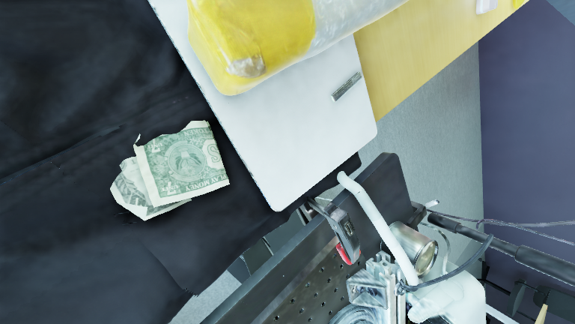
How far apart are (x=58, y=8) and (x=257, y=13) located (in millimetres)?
133

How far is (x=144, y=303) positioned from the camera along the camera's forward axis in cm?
15.6

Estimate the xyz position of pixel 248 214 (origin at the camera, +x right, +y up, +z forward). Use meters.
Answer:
(-0.042, -0.057, 0.198)

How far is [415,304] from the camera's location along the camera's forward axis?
0.947 feet

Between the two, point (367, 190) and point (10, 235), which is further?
point (367, 190)

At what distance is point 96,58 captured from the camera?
136mm

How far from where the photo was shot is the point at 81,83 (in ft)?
0.43

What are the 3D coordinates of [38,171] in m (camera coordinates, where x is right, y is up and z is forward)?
(-0.166, -0.006, 0.122)

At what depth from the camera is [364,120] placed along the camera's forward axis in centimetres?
26.4

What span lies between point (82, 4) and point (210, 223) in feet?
0.62

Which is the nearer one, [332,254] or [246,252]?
[332,254]

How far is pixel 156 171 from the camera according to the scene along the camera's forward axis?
0.15 m

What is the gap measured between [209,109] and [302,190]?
137 millimetres

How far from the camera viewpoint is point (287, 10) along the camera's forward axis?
12.6 centimetres

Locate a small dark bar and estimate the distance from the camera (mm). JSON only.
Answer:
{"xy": [346, 86], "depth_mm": 233}

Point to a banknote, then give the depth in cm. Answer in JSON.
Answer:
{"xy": [174, 165], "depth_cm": 16.3}

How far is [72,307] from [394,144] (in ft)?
5.54

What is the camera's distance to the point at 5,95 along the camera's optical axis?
113 mm
